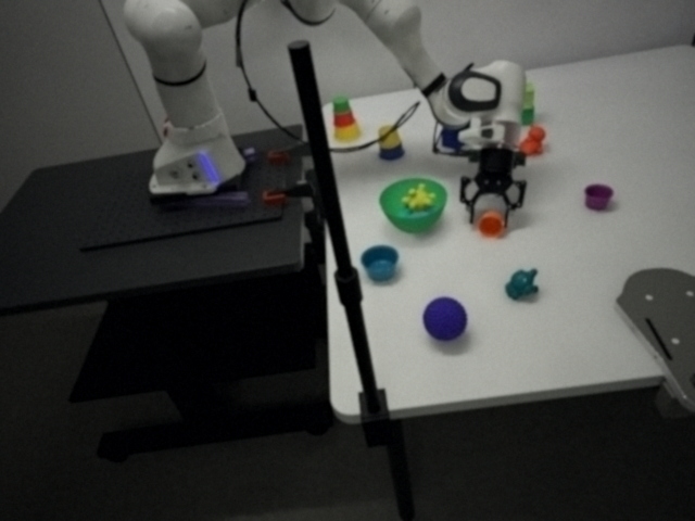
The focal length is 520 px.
How far is the purple cup near (597, 192) from where the picture was taken in centimetres? -> Roughly 117.3 centimeters.
Which one is farther, camera-wise: the orange toy near (528, 147) or the green bowl near (411, 224)? -> The orange toy.
how far away is the green bowl near (411, 224) from the blue cup near (380, 267)
Report lengths in centimetres. -> Roughly 11.5 centimeters.
Measure how far the purple cup near (597, 192) and the orange toy near (528, 147) are from each other. Report lengths in centimetres. -> Roughly 24.0 centimeters.
Work out how far the blue cup near (380, 267) is from the camera's viewpoint. Report lengths in centimetres. -> Roughly 111.7 centimeters.
Where along the depth axis is the yellow star toy near (415, 203), counting from the camera in centimetres? -> Roughly 116.5 centimeters.
